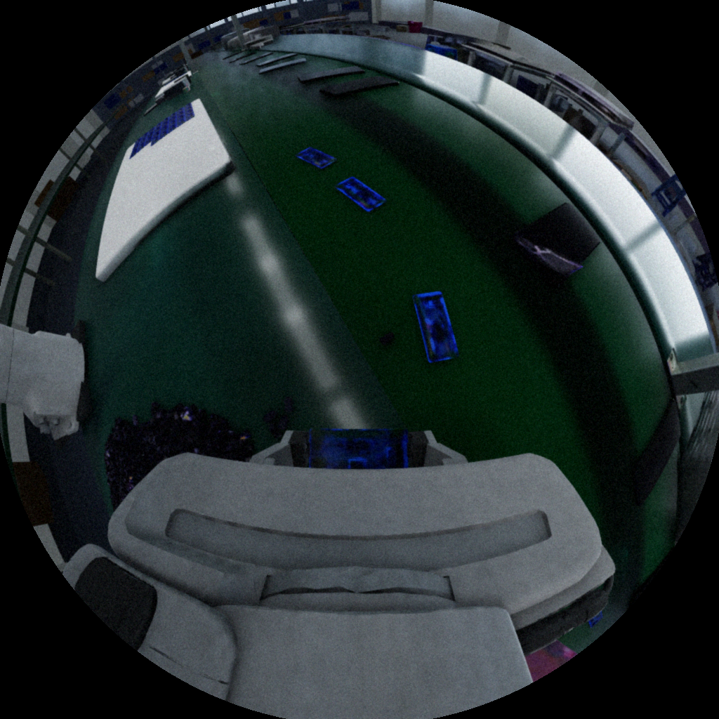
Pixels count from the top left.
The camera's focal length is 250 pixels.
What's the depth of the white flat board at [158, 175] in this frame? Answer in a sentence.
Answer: The camera is separated from the white flat board at [158, 175] by 28.4 cm.
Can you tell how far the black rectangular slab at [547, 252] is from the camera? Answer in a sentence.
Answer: Along the camera's viewing axis, the black rectangular slab at [547, 252] is 21.5 cm out.
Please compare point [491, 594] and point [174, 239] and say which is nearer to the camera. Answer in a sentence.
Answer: For point [491, 594] versus point [174, 239], closer to the camera is point [491, 594].
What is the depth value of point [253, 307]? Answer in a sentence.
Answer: Point [253, 307] sits 23.2 cm from the camera.
